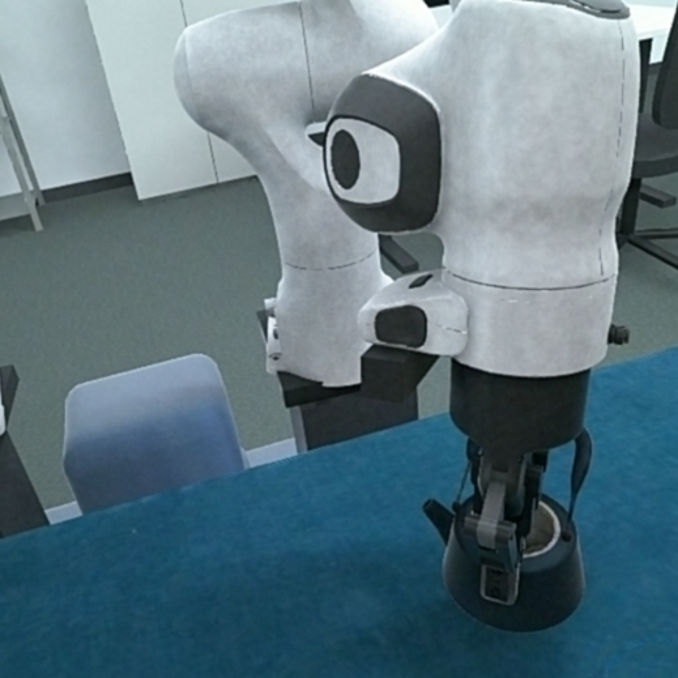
Need to know the nearer one: the spot at <315, 365> or the spot at <517, 375>. Tell me briefly.
It's the spot at <517, 375>.
closest to cam between the spot at <512, 208> and the spot at <21, 508>? Tell me briefly.
Pretty sure it's the spot at <512, 208>.
Any idea how far the spot at <517, 375> is from the spot at <21, 508>? Tell me briefly.
Straight line: 722mm.
Depth to the spot at <626, 153>, please. Tell me briefly.
Roughly 318mm from the viewpoint.
